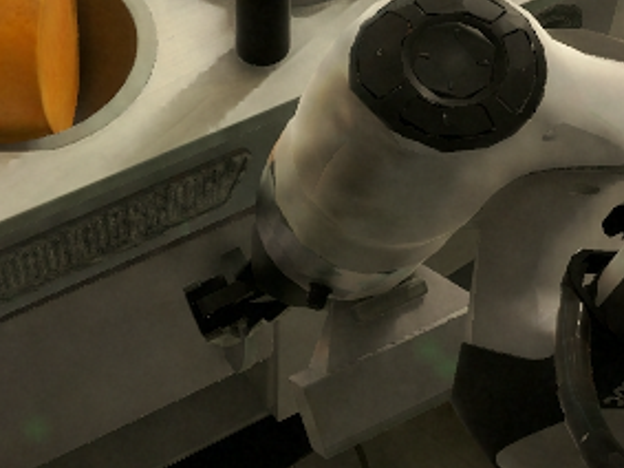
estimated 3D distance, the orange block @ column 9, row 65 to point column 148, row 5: 4.5 inches.
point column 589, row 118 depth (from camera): 20.0 inches.
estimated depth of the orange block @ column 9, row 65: 28.5 inches.
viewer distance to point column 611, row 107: 20.4 inches.
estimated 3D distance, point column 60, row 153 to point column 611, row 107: 13.2 inches.
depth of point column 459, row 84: 19.0 inches.
